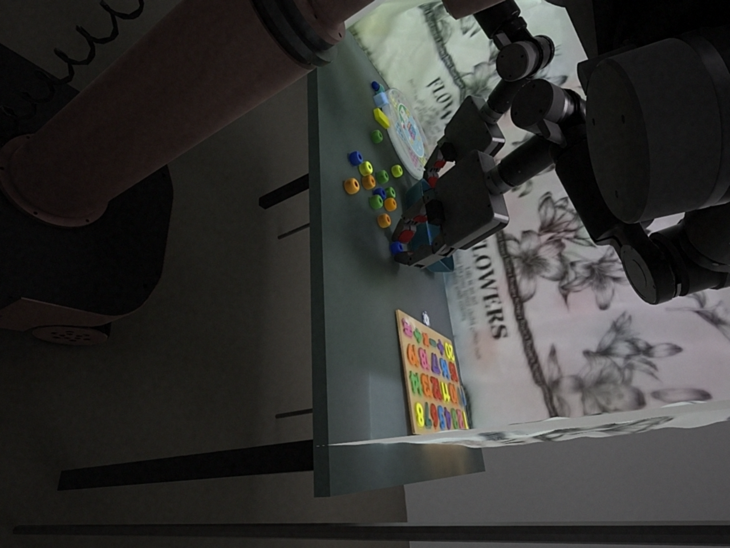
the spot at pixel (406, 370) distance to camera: 74.8 cm
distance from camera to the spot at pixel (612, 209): 25.7 cm
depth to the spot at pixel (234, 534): 51.6 cm
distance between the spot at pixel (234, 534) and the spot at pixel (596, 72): 60.2 cm
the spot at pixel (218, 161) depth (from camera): 158.4 cm
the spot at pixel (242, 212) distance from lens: 162.1 cm
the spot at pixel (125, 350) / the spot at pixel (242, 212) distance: 71.6 cm
